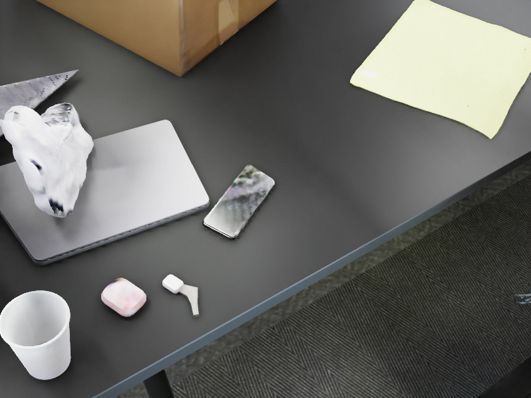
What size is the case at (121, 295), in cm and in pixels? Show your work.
True size ≈ 5.9 cm
Endpoints: (107, 286), (139, 308)
Size in the image = sqrt((139 - 107)^2 + (308 - 286)^2) = 39 px
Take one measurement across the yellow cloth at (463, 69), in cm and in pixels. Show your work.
True size ≈ 30.9 cm
Endpoints: (384, 38), (518, 91)
Size in the image = sqrt((518 - 384)^2 + (91 - 38)^2) = 144 px
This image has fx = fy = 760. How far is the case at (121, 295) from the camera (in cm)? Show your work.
Depth = focal length * true size / size in the image = 760 * 5.9 / 39 = 115.0 cm
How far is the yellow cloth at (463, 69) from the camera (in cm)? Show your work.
Depth = focal length * true size / size in the image = 760 * 30.9 / 144 = 163.1 cm
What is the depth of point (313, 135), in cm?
141.8
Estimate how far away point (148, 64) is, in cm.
149.8
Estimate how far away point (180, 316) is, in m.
1.129
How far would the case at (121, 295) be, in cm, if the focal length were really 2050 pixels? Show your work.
Depth = focal length * true size / size in the image = 2050 * 5.9 / 39 = 310.1 cm
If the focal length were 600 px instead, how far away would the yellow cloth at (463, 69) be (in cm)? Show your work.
Depth = focal length * true size / size in the image = 600 * 30.9 / 144 = 128.8 cm
